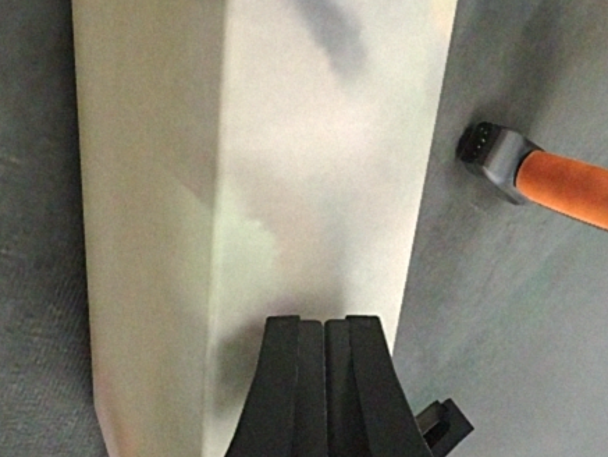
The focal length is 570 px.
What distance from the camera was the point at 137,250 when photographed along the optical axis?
16.5cm

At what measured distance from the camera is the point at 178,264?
5.15 inches

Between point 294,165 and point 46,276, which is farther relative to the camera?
point 46,276

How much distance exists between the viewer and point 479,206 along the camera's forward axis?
40.3cm

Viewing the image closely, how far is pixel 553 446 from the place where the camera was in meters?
0.638

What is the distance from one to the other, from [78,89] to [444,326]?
0.314m

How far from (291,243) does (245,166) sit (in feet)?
0.068

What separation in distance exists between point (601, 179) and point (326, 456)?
0.286 metres

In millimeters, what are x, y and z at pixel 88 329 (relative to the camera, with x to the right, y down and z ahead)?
(-101, 47, 267)

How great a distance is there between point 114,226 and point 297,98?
10.5 cm

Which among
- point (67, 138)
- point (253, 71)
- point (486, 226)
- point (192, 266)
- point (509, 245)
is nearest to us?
point (253, 71)

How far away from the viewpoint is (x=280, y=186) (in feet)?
0.369

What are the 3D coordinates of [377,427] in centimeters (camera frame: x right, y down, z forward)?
(1.2, 3.3, 9.5)

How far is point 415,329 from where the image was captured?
41.2cm

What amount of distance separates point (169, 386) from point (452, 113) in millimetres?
266

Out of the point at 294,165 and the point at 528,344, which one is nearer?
the point at 294,165

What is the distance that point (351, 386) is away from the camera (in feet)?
0.342

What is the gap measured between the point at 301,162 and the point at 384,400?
0.047 meters

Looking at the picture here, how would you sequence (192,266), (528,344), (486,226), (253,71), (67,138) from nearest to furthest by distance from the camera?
(253,71) → (192,266) → (67,138) → (486,226) → (528,344)

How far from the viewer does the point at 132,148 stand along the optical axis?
15.7 cm

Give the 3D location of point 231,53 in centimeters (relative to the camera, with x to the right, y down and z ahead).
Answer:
(-1.2, -3.0, 9.8)

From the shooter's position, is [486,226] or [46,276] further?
[486,226]

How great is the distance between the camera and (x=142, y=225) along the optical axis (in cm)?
15.6
